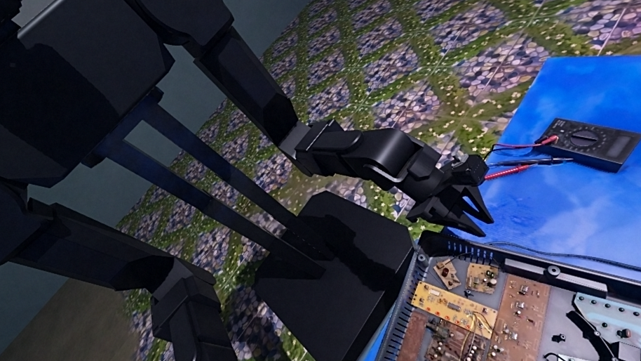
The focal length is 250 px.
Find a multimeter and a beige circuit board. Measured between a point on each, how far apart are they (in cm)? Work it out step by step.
Multimeter: at (607, 146), depth: about 39.9 cm
Beige circuit board: at (482, 273), depth: about 40.0 cm
Gap in the image plane: about 28.5 cm
Depth gap = 40.0 - 39.9 = 0.1 cm
Total distance = sqrt(gap in the image plane^2 + depth gap^2) = sqrt(28.5^2 + 0.1^2) = 28.5 cm
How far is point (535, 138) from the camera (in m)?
0.483
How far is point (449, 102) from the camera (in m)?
1.504
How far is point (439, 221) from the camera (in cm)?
37.8
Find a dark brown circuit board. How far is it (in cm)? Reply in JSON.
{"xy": [447, 335], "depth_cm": 36.7}
